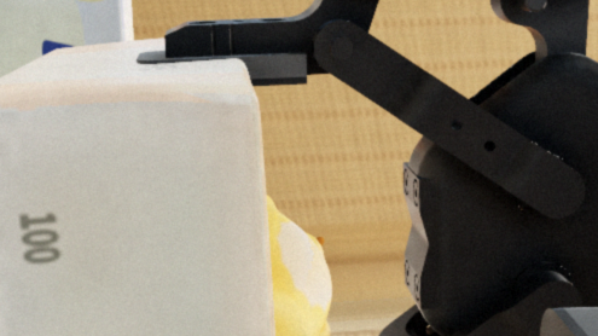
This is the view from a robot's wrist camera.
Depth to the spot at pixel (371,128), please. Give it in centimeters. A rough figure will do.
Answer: Roughly 153 centimeters.
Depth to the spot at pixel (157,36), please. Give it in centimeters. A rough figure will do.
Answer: Roughly 149 centimeters.
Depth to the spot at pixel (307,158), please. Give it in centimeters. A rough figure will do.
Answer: Roughly 152 centimeters.
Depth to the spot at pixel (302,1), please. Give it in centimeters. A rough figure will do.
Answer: Roughly 151 centimeters.
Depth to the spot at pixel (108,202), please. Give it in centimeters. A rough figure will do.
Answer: Roughly 18 centimeters.
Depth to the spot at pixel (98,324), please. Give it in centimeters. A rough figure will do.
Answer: Roughly 19 centimeters.
